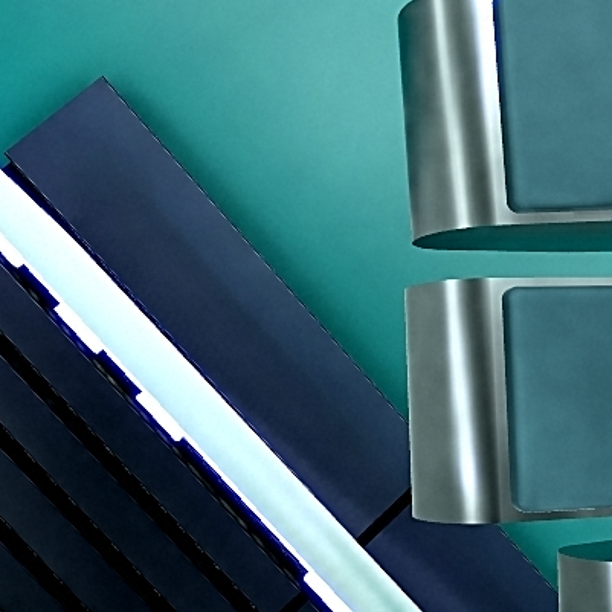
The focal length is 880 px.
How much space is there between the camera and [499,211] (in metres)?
0.084

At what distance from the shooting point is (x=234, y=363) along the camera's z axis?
239mm

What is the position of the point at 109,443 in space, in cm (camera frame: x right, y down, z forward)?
(-5.1, 3.6, 23.4)

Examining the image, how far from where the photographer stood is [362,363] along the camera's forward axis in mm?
256

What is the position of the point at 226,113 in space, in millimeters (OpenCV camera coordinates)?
(-22, -55, 256)

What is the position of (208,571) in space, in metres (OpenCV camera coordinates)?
(-0.026, 0.073, 0.241)

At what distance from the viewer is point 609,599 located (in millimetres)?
88

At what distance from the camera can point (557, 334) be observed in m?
0.085

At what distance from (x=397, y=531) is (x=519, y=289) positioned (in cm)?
16.8

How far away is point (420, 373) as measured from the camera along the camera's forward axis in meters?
0.090

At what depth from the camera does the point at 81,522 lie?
0.239 metres

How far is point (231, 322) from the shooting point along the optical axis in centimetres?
23.9

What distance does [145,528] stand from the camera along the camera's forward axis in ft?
0.765
